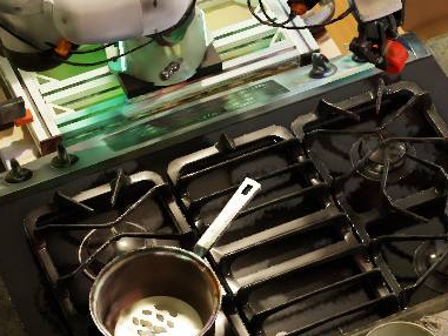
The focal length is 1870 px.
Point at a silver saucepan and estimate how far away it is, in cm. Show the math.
Pixel: (136, 269)
Opposite edges: (119, 255), (220, 286)
Span in the image = √((220 − 119)² + (286 − 255)²) = 106 px
True span ≈ 15.2 cm
Distance = focal length × true span / span in the image = 1870 × 15.2 / 106 = 268.2 cm
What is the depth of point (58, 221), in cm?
285.0
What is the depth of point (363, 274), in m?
2.700
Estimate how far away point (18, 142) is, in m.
3.090
